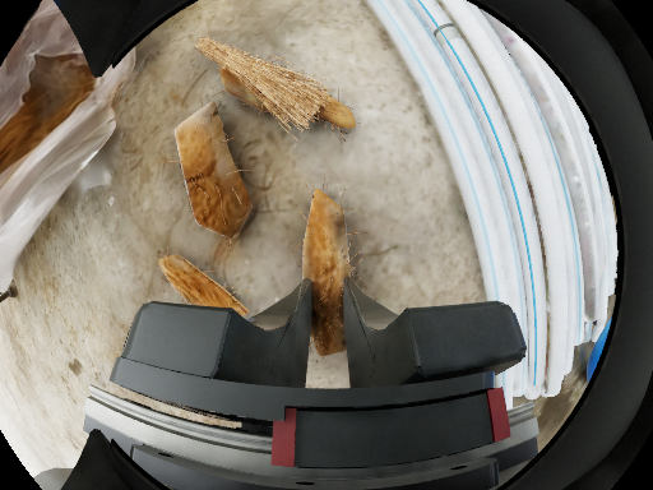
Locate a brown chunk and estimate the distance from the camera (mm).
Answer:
(209, 160), 129 mm

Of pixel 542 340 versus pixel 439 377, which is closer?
pixel 439 377

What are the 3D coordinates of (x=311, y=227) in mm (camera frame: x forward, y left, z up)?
(138, 8, 9)

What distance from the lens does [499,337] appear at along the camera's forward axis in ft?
0.099

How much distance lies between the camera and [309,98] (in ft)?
0.409

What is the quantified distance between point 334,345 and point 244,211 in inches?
3.55

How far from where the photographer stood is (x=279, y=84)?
0.392 ft

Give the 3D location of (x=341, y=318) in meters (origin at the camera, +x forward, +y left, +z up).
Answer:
(0.138, -0.008, -0.040)

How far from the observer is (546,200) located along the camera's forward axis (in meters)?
0.110

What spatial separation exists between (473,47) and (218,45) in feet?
0.520

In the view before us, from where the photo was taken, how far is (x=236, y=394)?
2.7 centimetres

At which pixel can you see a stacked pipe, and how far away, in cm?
(432, 45), 12.8 cm

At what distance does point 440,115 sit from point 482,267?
101 millimetres

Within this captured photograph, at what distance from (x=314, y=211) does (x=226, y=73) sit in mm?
108

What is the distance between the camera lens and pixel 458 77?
5.14 inches

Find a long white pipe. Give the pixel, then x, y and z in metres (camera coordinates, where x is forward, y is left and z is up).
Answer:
(491, 124), at (0.122, -0.100, 0.073)

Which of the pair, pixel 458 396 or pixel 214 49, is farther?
pixel 214 49

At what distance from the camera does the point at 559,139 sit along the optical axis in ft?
0.383

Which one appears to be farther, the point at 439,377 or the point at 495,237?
the point at 495,237

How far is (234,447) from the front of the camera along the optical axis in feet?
0.089
